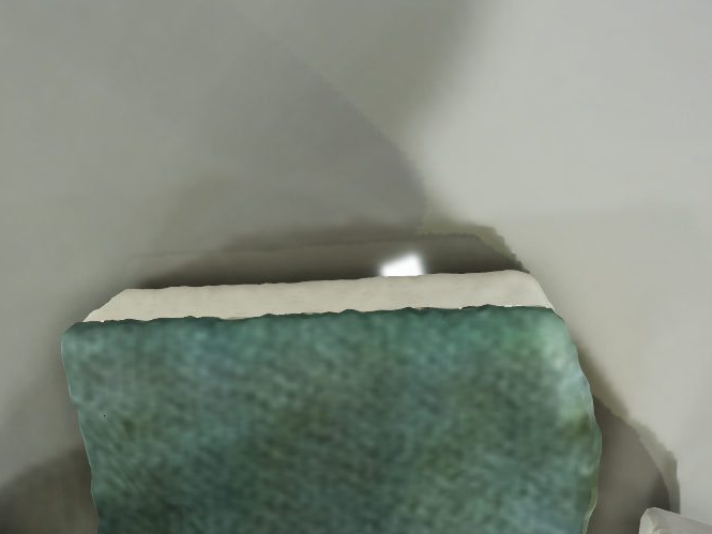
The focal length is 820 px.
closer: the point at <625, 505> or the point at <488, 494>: the point at <488, 494>
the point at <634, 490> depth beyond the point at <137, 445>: 3.6 centimetres
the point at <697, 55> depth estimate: 13.2 centimetres
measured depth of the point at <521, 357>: 11.2 centimetres
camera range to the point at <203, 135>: 12.9 centimetres
